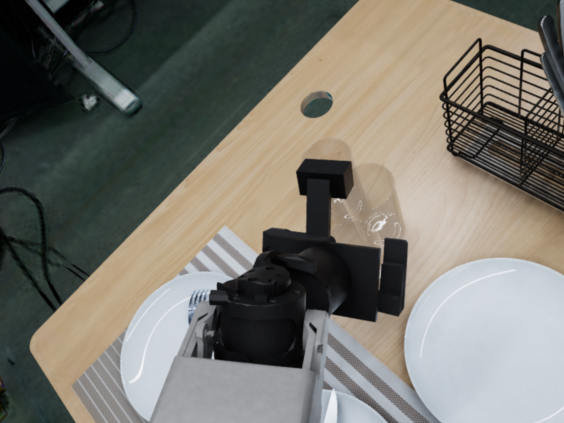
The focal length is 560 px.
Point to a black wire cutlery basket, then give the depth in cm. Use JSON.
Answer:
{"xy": [511, 127], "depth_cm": 70.5}

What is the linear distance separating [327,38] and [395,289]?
1.730 feet

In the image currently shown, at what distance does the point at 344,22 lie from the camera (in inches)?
35.42

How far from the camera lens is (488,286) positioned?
625mm

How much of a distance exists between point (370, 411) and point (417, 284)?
15.8 cm

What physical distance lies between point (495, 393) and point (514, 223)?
19.8cm

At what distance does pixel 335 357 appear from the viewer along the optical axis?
0.65 metres

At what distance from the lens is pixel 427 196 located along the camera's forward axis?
2.327ft

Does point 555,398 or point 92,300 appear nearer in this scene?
point 555,398

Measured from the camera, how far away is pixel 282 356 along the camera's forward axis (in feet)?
1.21

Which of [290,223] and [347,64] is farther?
[347,64]

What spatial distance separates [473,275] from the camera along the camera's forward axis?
24.87 inches

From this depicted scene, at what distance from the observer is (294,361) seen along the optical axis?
1.229 feet

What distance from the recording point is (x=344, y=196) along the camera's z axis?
47.0 centimetres

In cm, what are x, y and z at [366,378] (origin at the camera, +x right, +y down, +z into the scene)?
(9.5, 18.7, 62.5)

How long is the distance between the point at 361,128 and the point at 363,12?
224 mm

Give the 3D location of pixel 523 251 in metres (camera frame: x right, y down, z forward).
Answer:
(0.272, 0.045, 0.639)

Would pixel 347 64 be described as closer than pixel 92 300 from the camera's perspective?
No
